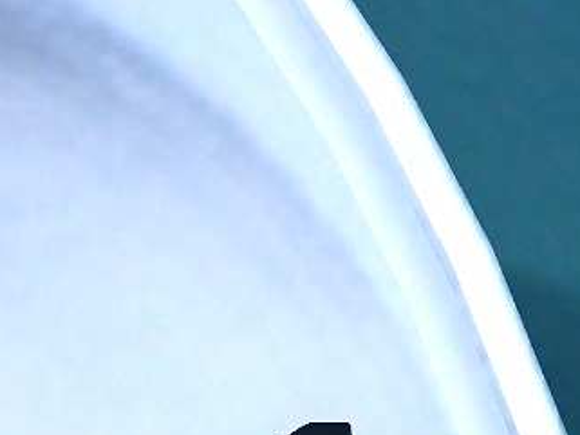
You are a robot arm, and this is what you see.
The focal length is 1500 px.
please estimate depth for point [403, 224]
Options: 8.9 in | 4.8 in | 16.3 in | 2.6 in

2.6 in

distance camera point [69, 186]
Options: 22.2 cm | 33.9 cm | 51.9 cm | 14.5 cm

14.5 cm

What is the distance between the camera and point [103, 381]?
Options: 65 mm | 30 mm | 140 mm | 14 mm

140 mm

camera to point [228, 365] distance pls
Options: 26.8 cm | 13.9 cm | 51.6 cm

13.9 cm

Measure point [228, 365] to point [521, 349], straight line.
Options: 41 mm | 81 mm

81 mm

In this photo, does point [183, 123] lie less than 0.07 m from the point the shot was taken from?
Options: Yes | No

No

